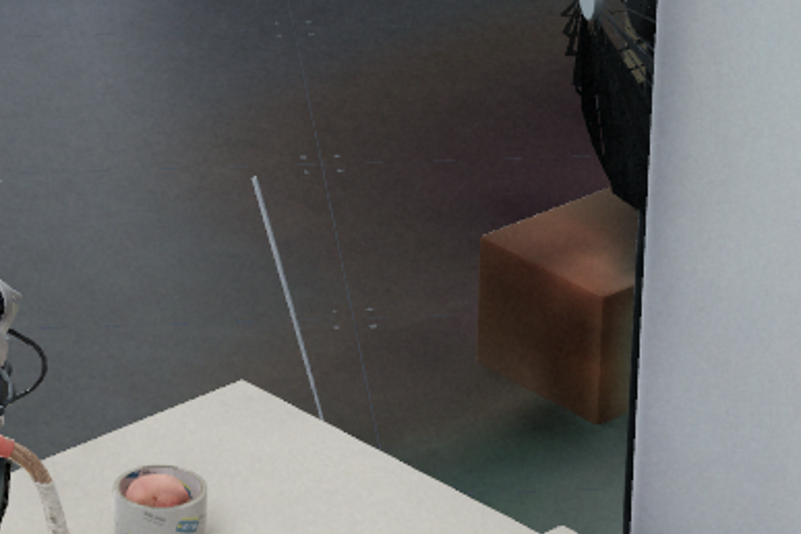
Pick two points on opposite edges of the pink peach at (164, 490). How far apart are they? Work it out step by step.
True size ≈ 5.3 cm
Edges: (128, 490), (186, 490)
Size in the image = 186 − 128 = 58 px
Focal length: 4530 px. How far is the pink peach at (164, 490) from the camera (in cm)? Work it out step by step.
Depth = focal length × true size / size in the image = 4530 × 5.3 / 58 = 413.9 cm
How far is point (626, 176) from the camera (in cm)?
456.8
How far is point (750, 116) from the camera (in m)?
3.759
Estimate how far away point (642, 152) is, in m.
4.472
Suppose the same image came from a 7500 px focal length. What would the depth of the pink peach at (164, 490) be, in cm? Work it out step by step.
Depth = focal length × true size / size in the image = 7500 × 5.3 / 58 = 685.3 cm
